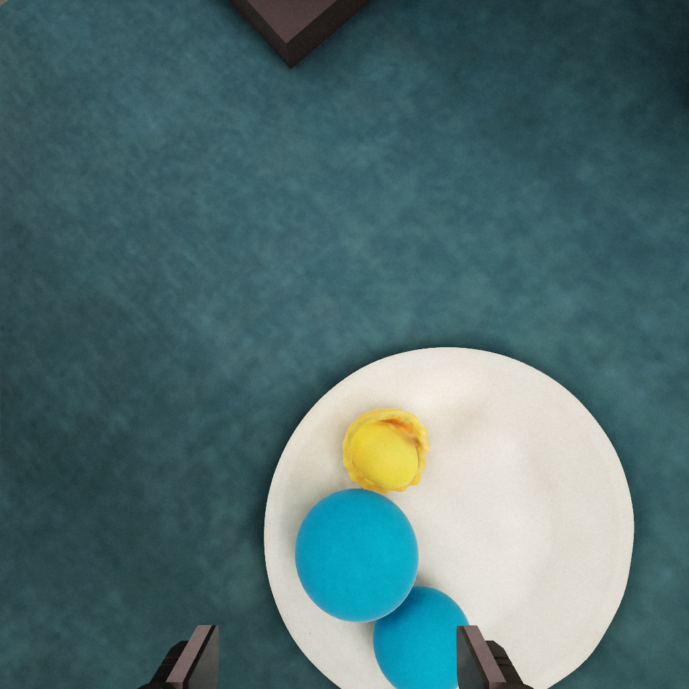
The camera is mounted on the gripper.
1. At what distance from the camera does point (529, 75) appear? Spell it out.
Three hundred eight millimetres.
2. Checking: how far is the large blue ball near (358, 537) from my camera right now? Spell it out.
Two hundred thirty-nine millimetres.
3. What's the distance from my viewpoint to point (150, 78)? Spell it out.
Three hundred eight millimetres.
4. Tell me the distance from the viewpoint to point (97, 651). Spell it out.
Two hundred ninety-five millimetres.
